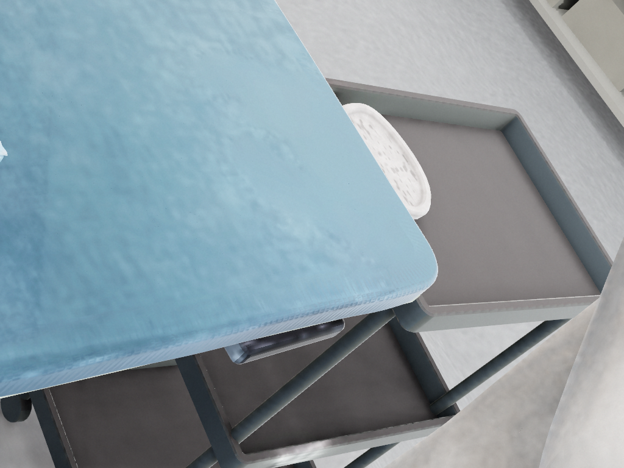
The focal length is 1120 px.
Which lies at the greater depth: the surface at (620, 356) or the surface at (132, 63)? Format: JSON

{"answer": "surface at (132, 63)"}

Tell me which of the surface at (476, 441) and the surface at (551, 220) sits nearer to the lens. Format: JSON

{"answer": "surface at (476, 441)"}

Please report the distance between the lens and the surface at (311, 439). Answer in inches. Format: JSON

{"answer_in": 52}

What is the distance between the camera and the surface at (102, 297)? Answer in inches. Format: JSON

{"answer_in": 27}

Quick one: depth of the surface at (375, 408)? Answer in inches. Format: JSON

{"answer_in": 57}

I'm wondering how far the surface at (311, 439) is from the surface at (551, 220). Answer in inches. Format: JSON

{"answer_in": 16}

